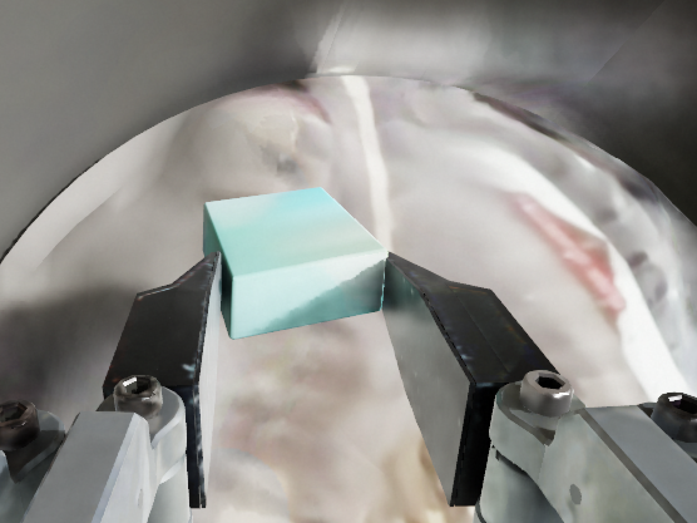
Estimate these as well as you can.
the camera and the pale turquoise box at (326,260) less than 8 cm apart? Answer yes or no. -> No.
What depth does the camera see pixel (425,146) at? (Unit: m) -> 0.247 m.
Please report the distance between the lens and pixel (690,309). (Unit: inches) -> 9.1 in.
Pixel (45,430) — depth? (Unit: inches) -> 2.4 in.
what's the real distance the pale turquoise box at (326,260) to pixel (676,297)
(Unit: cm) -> 15.8 cm.
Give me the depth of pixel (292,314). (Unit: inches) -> 4.8 in.
